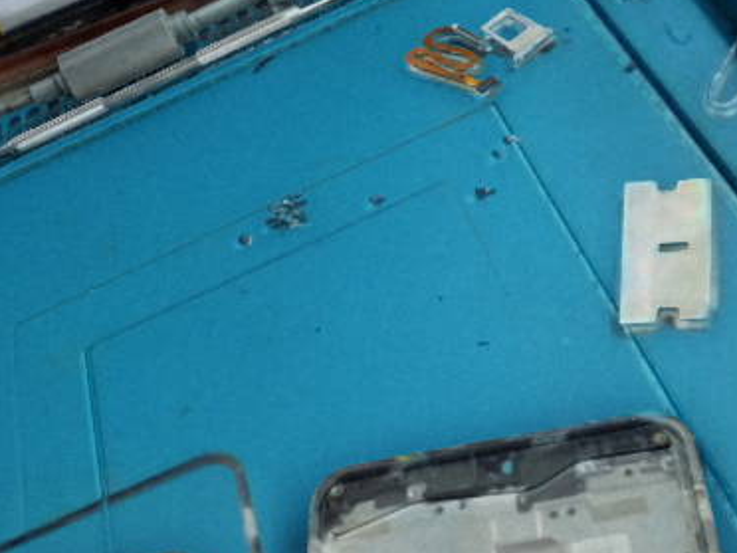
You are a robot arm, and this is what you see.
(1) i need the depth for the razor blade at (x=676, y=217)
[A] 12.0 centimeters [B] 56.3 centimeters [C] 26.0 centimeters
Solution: C
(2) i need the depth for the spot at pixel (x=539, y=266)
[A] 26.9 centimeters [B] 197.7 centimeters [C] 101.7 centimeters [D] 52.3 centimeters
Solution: A
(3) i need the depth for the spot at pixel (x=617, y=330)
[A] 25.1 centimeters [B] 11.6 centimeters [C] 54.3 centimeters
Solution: A
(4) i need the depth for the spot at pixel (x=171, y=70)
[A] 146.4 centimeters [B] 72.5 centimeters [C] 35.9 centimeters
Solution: C
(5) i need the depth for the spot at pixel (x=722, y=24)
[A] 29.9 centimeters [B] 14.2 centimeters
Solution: A
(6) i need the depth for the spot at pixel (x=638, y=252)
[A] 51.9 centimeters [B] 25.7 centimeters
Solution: B
